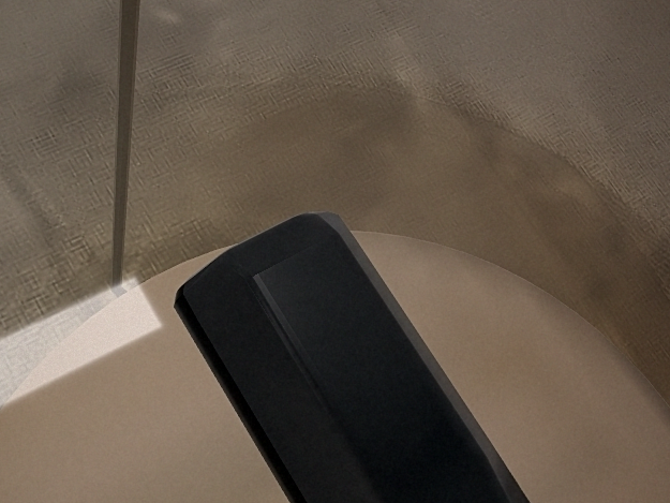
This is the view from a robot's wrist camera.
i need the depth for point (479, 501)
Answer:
around 165 millimetres
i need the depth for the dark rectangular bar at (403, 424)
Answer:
around 165 millimetres
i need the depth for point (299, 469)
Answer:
around 168 millimetres
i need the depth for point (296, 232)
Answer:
around 179 millimetres
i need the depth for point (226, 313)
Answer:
around 172 millimetres
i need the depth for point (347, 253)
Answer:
around 177 millimetres
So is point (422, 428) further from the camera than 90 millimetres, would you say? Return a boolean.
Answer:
true
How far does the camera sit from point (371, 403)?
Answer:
around 165 millimetres
